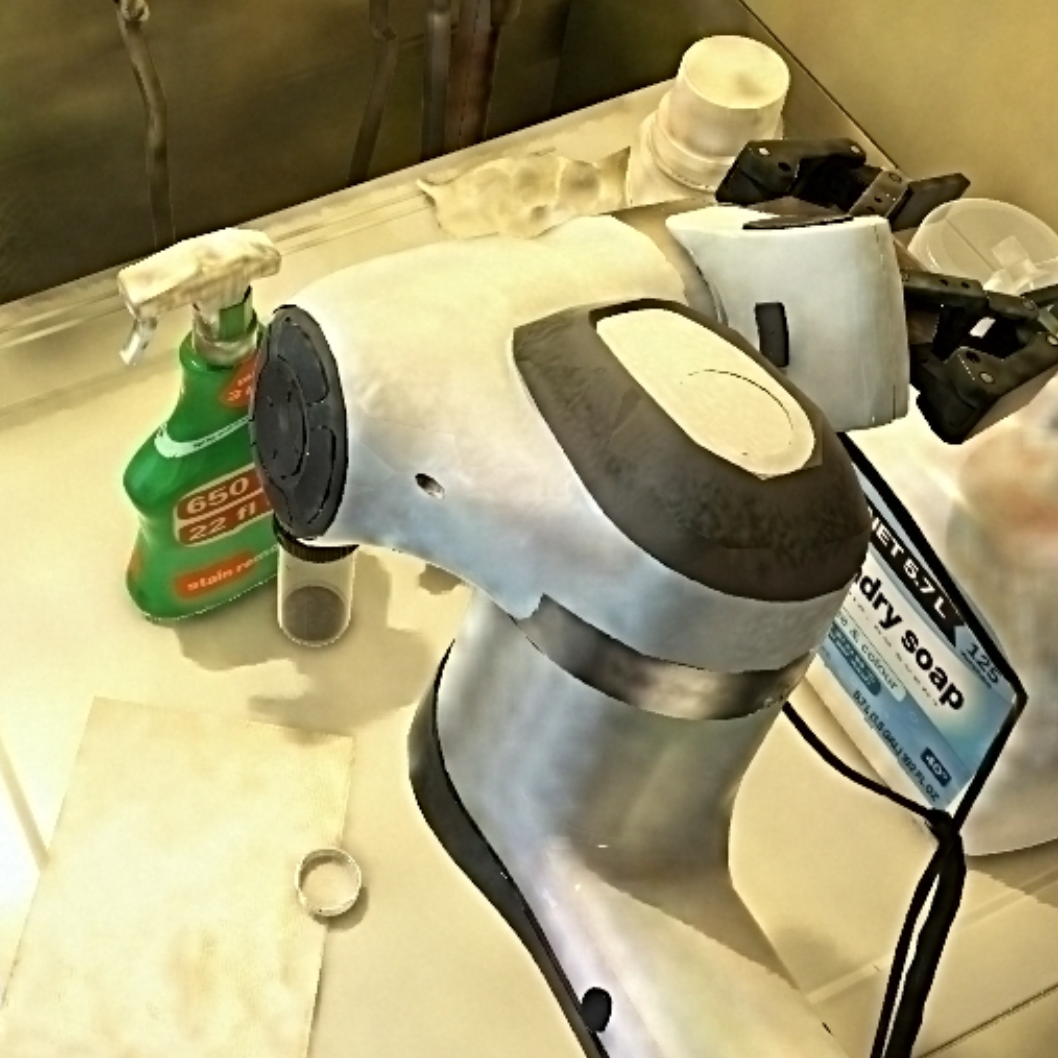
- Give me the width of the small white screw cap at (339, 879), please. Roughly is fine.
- 3 cm.
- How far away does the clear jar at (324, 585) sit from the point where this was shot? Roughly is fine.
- 86 cm.
